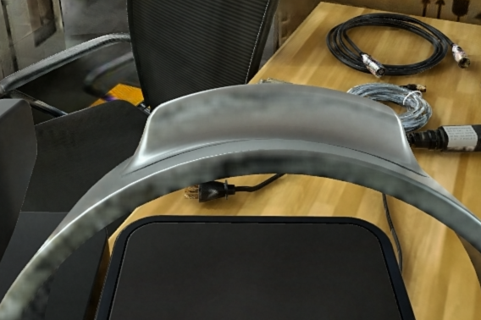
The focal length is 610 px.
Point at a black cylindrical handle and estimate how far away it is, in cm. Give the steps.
Position in the image: (461, 140)
Endpoints: (461, 125), (462, 152)
Span in pixels = √((462 − 461)² + (152 − 125)²) = 27 px
Real span ≈ 3.9 cm
Distance from the camera = focal length × real span / span in pixels = 610 × 3.9 / 27 = 88.1 cm
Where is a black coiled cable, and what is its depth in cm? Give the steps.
Position in the image: (395, 22)
Endpoints: (328, 48), (450, 40)
Span in pixels = √((450 − 328)² + (48 − 40)²) = 122 px
Real span ≈ 24.6 cm
Distance from the camera = focal length × real span / span in pixels = 610 × 24.6 / 122 = 123.0 cm
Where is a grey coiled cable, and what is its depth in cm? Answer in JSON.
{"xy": [378, 88], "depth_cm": 100.8}
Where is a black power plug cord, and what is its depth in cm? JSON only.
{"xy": [220, 191], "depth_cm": 76.0}
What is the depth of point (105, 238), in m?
0.26
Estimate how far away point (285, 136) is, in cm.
11.9
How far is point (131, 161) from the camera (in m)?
0.12
